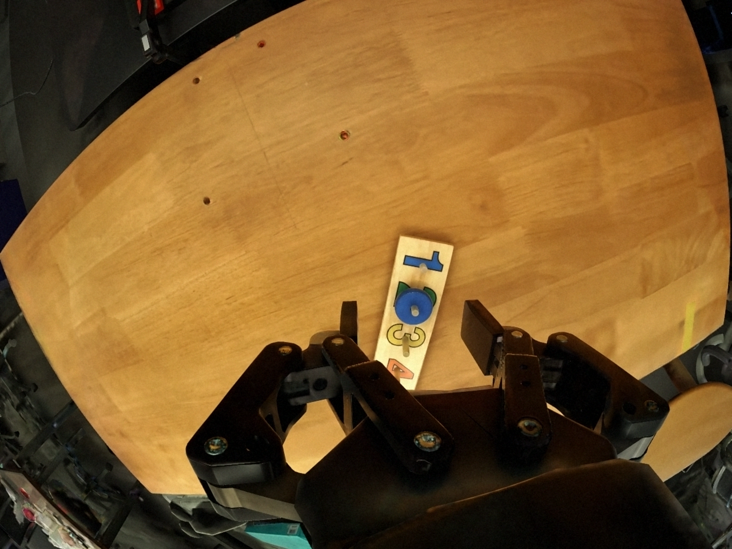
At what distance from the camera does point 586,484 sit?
1.24 inches

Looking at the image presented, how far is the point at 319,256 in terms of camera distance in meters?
0.338

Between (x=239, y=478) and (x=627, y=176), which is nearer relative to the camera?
(x=239, y=478)

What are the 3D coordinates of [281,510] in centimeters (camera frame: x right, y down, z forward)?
(-2.0, 5.6, 6.4)

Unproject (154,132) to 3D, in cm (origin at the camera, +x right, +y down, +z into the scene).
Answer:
(-23.6, -15.8, 30.0)

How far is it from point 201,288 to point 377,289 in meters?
0.203

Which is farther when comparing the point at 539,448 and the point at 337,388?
the point at 337,388

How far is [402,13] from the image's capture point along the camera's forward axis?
25.4 cm

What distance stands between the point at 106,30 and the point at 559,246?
23.93 inches

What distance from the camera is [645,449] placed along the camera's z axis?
0.074 metres

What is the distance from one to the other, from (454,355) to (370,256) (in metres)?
0.151

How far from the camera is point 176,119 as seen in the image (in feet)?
0.967

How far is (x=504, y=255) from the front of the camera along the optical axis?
1.077 ft

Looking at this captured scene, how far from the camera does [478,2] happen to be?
244 mm

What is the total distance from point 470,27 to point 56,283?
0.653 meters

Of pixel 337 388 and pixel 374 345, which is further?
pixel 374 345

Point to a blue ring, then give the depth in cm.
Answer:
(424,299), 32.4 cm

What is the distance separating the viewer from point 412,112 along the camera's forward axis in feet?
0.945
